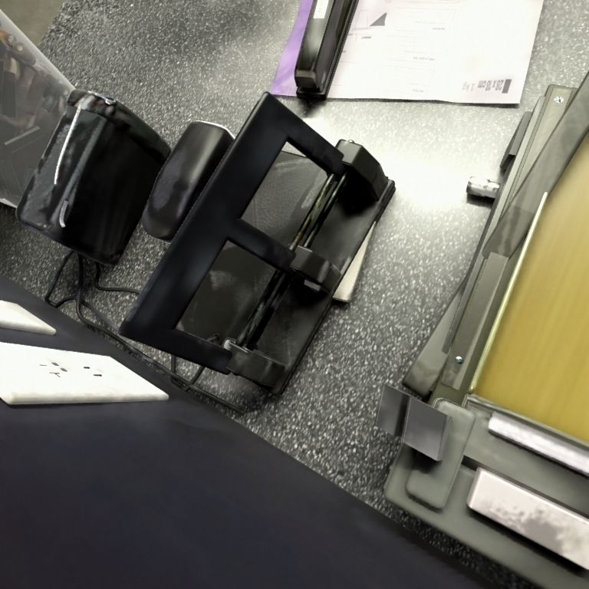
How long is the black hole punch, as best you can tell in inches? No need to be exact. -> 9 in
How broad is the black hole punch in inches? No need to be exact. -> 6 in
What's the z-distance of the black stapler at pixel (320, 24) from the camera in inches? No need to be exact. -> 15 in
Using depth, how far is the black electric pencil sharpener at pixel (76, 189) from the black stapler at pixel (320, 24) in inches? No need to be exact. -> 12 in
